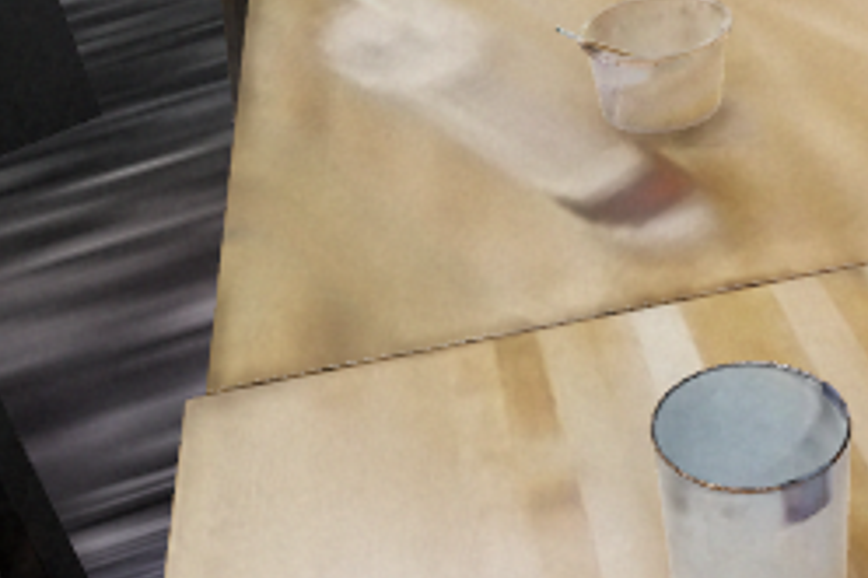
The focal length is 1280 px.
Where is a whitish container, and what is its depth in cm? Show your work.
Position in the image: (680, 36)
Edges: (588, 63), (723, 63)
Size in pixels = 723 - 588 = 135 px
Real size: about 8.8 cm
Depth = focal length * real size / size in pixels = 1280 * 8.8 / 135 = 83.4 cm
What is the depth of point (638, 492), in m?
0.599
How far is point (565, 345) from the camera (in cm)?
69.7
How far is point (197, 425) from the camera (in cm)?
70.0
